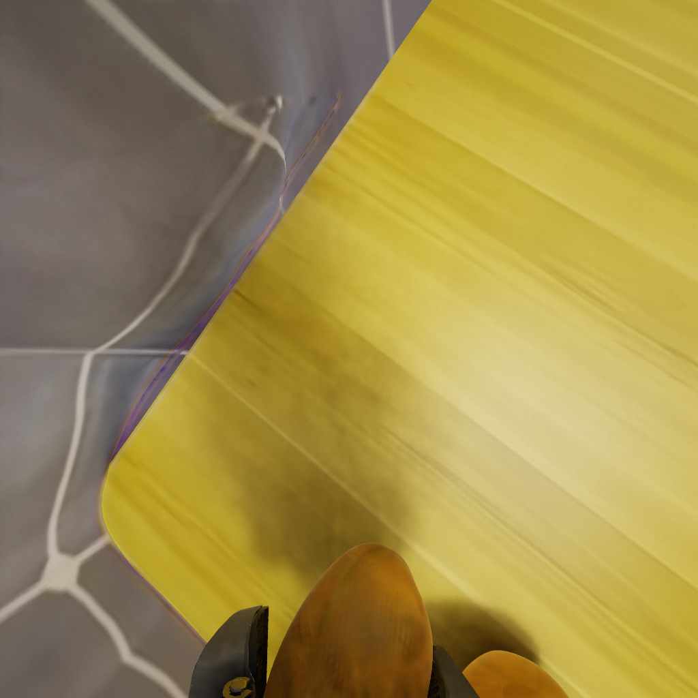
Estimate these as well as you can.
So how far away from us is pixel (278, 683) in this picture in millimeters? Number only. 123
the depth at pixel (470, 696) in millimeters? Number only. 124
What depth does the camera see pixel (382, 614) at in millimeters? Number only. 132
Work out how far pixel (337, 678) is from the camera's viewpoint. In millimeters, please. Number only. 118
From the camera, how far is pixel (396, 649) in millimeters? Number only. 125
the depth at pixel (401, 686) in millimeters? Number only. 120
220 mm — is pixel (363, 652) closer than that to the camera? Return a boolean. true
